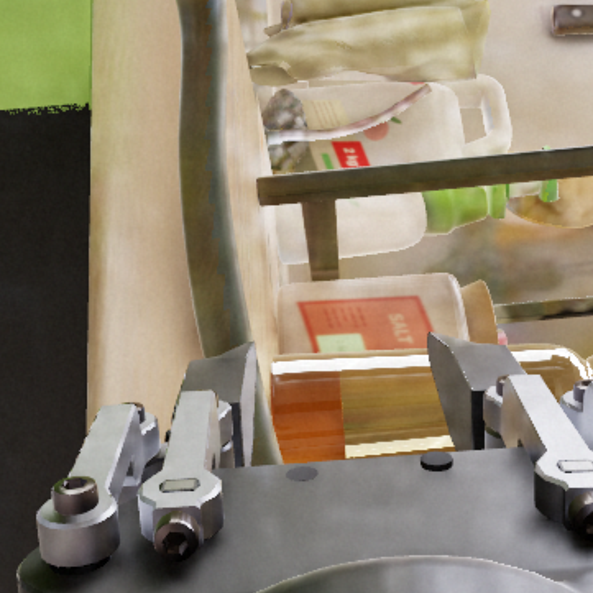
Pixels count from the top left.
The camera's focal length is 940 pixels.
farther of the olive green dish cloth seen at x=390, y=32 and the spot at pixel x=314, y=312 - The olive green dish cloth seen at x=390, y=32.
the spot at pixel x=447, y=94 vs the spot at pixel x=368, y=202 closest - The spot at pixel x=368, y=202.
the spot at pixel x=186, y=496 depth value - 0.121 m.
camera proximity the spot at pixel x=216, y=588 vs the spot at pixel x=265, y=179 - The spot at pixel x=216, y=588.
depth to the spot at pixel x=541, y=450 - 0.131 m.
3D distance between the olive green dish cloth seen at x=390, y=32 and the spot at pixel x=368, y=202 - 0.162 m.
